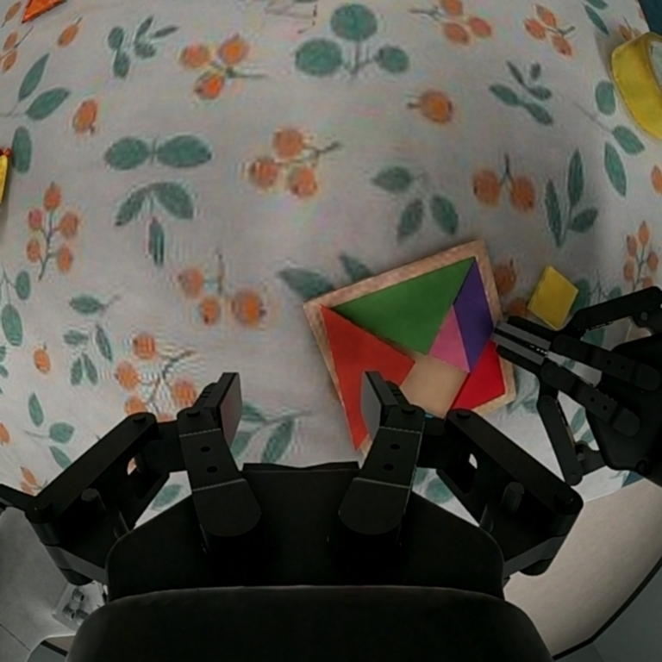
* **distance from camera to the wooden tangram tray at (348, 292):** 198 millimeters.
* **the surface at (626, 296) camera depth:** 138 millimeters.
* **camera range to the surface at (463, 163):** 188 millimeters.
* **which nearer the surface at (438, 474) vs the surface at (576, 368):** The surface at (438, 474).
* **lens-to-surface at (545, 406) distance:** 165 millimeters.
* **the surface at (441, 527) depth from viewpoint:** 61 millimeters.
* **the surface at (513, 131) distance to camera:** 182 millimeters.
